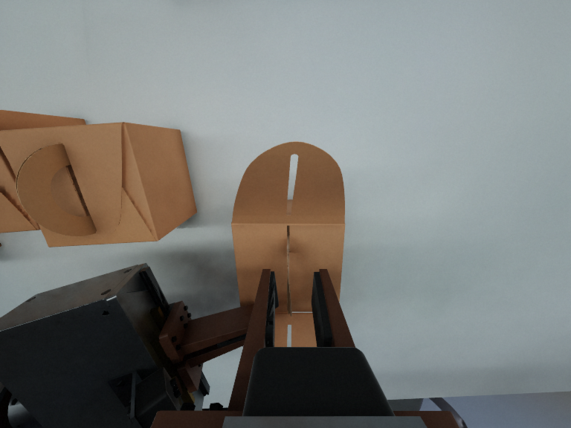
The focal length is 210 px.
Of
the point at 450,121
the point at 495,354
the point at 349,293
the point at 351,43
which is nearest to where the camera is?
the point at 351,43

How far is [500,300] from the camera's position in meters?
0.294

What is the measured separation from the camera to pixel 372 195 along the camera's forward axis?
0.247 meters

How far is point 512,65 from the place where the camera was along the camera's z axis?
20.5cm

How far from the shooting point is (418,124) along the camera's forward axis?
0.222 m

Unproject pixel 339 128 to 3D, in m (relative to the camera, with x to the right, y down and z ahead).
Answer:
(0.058, -0.092, 0.223)

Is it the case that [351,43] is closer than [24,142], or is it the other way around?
[24,142]

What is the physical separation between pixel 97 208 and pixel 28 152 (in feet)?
0.185

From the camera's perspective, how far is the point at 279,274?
0.186m

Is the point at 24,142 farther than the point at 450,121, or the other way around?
the point at 450,121

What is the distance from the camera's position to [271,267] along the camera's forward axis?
7.25 inches

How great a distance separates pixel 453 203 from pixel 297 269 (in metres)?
0.212

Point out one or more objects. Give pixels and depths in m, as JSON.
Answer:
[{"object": "brown paper box", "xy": [59, 180], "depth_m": 0.155}]

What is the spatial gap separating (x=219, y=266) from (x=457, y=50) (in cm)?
35.3

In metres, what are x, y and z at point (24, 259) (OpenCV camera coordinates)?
(-0.349, 0.061, 0.275)

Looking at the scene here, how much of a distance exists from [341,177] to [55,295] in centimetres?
21.5

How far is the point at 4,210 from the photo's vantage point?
16.5cm

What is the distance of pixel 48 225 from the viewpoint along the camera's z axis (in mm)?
139
